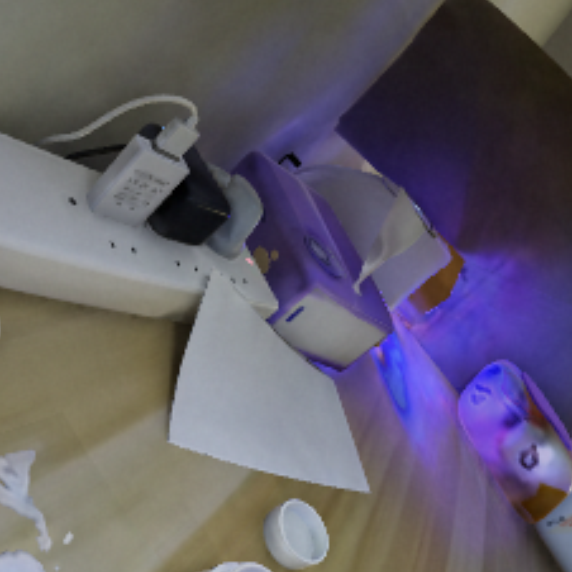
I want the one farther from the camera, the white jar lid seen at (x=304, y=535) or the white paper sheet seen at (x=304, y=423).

The white paper sheet

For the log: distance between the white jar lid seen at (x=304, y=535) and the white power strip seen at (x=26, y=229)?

About 18.8 cm

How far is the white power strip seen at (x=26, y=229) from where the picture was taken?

About 18.5 cm

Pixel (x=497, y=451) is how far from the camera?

About 48.9 cm

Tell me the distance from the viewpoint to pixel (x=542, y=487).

About 46.0 cm

